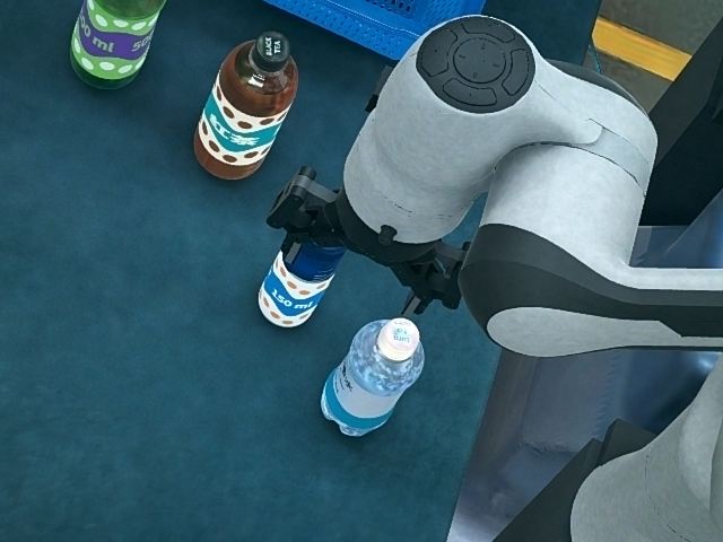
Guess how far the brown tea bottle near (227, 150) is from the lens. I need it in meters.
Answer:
around 2.13 m
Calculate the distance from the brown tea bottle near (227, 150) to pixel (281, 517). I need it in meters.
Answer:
around 0.31 m
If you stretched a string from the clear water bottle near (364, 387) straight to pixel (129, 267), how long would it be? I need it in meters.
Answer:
around 0.25 m
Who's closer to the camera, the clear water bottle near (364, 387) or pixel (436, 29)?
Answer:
pixel (436, 29)
